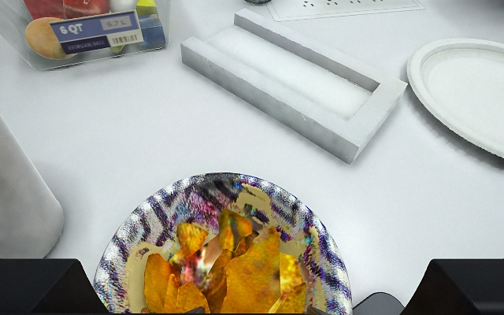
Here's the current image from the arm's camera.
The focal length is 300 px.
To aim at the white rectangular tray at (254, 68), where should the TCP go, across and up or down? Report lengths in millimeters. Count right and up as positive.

[-2, 88]

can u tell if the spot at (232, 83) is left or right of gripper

left

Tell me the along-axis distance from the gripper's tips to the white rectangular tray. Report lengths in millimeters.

246

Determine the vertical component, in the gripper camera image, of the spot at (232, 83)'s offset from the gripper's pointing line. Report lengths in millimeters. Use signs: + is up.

76

